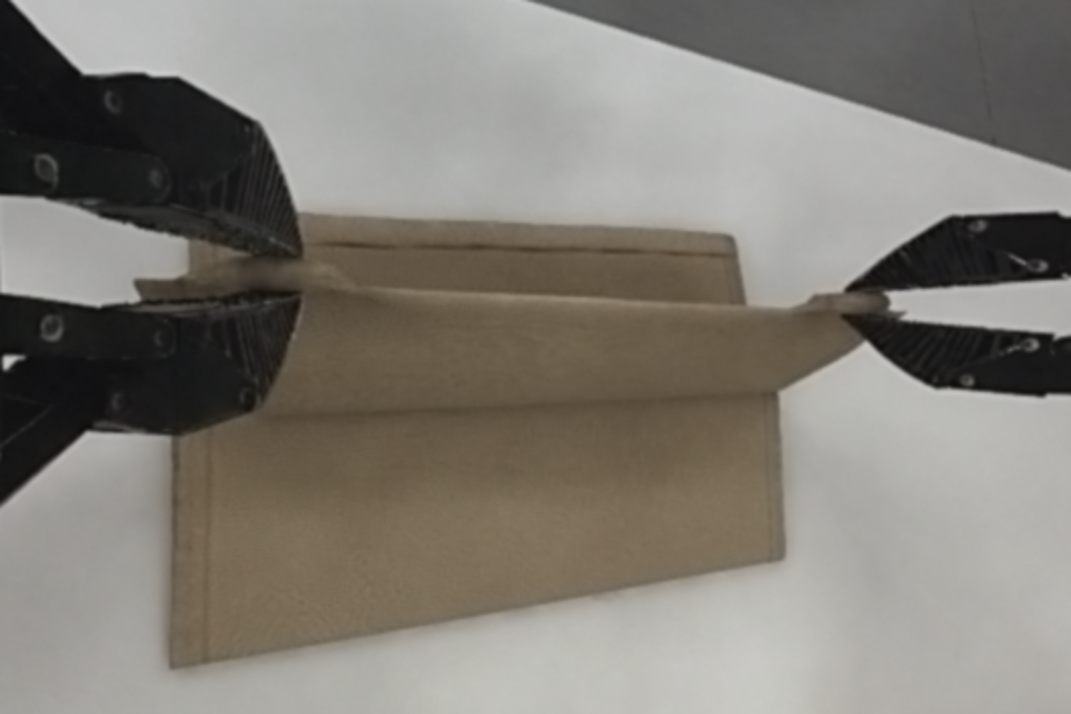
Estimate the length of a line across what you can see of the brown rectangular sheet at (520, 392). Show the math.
Actual span ≈ 21.1 cm
Edge pixels: (491, 220), (557, 602)
Apparent span = √((557 − 491)² + (602 − 220)²) = 388 px
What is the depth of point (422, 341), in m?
0.238
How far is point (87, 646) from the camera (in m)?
0.251
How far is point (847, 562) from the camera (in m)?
0.405
